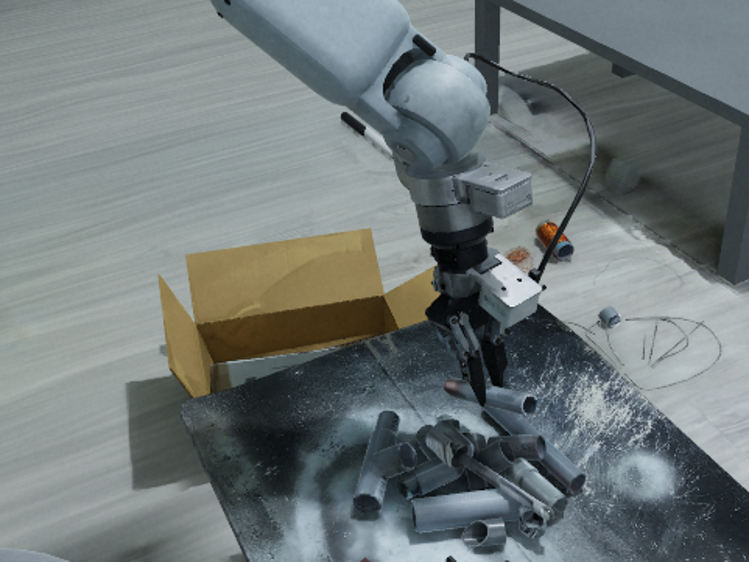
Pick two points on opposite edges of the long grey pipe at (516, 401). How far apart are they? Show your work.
Real span ≈ 5.3 cm
Edges: (486, 395), (537, 406)
Span in the image = √((537 - 486)² + (406 - 395)²) = 52 px
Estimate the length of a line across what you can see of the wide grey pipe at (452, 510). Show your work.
Real span ≈ 9.9 cm
Edges: (412, 516), (518, 502)
Span in the image = √((518 - 412)² + (516 - 502)²) = 107 px
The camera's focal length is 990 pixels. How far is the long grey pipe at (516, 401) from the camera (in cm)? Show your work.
Distance = focal length × real span / span in the image = 990 × 5.3 / 52 = 100.9 cm
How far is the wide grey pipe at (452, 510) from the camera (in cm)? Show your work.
Distance = focal length × real span / span in the image = 990 × 9.9 / 107 = 91.6 cm
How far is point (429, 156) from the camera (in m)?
0.865
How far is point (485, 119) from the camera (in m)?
0.876
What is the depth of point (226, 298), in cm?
151.3
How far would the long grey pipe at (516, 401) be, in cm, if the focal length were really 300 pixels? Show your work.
Distance = focal length × real span / span in the image = 300 × 5.3 / 52 = 30.6 cm
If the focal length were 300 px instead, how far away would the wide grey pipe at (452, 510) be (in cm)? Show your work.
Distance = focal length × real span / span in the image = 300 × 9.9 / 107 = 27.8 cm
